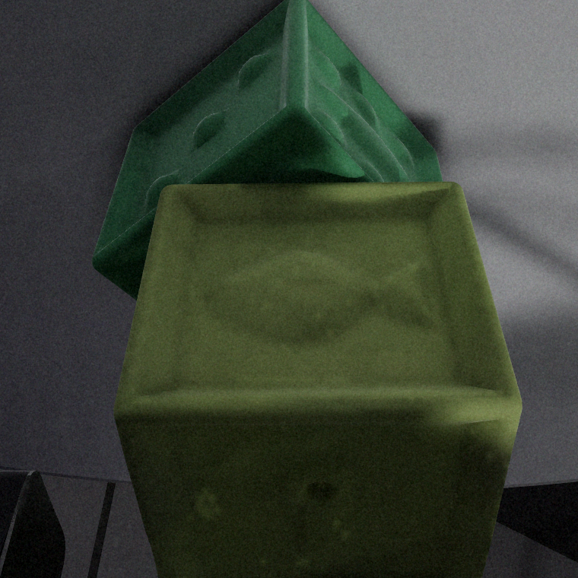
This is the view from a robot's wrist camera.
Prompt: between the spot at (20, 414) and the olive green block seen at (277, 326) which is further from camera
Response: The spot at (20, 414)

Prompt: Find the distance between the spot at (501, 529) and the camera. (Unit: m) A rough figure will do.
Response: 1.58 metres

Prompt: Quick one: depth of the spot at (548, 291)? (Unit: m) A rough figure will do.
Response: 0.23 metres

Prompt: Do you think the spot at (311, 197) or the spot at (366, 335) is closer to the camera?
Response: The spot at (366, 335)

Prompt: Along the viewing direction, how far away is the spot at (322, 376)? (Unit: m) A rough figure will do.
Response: 0.11 metres

